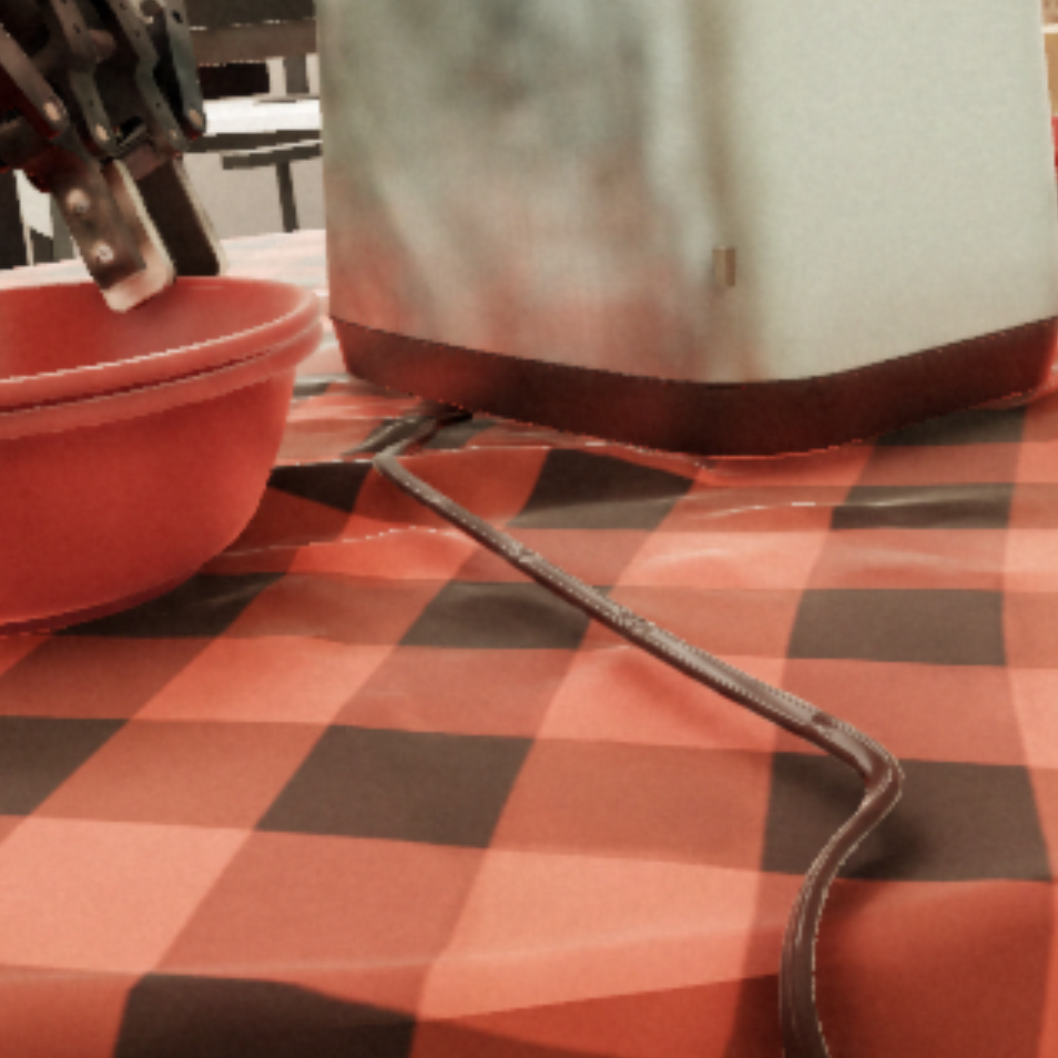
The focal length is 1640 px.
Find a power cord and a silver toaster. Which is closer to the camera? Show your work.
Power cord: at (800, 949), depth ≈ 21.1 cm
Silver toaster: at (823, 184), depth ≈ 42.2 cm
Depths: 21.1 < 42.2
Closer to the camera: power cord
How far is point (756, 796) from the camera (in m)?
0.26
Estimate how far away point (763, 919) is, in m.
0.22
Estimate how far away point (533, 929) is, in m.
0.23
